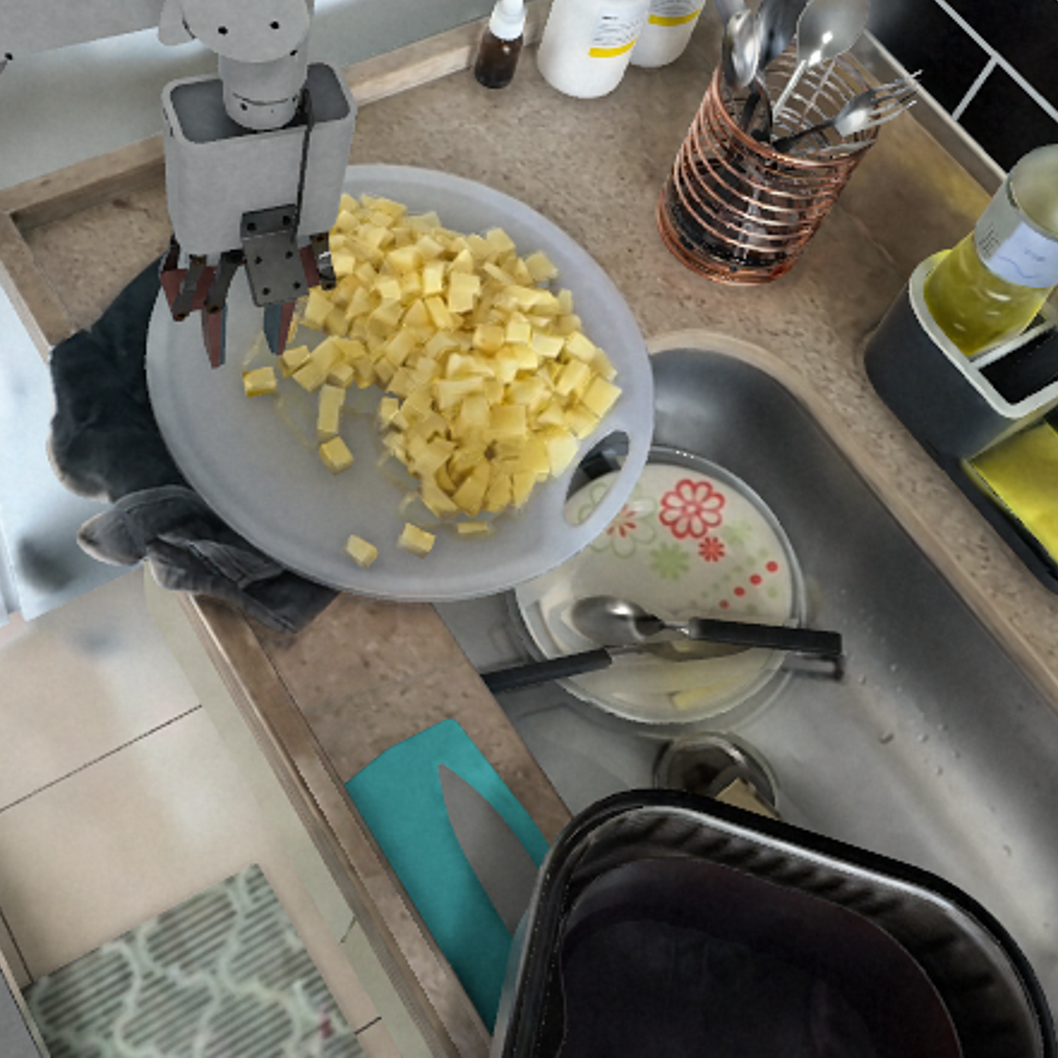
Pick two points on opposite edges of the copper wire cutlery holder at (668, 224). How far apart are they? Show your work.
Actual span: about 10.6 cm
Opposite edges: (679, 151), (820, 226)
Apparent span = sqrt((820 - 679)^2 + (226 - 151)^2) = 160 px
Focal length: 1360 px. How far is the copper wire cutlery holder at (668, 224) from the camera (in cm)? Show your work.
Distance from the camera = focal length * actual span / apparent span = 1360 * 10.6 / 160 = 90.1 cm
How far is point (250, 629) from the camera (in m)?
0.766
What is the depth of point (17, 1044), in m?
1.085
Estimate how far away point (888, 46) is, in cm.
93.1
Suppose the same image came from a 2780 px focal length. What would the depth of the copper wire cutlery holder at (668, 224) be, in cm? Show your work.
Distance from the camera = focal length * actual span / apparent span = 2780 * 10.6 / 160 = 184.2 cm
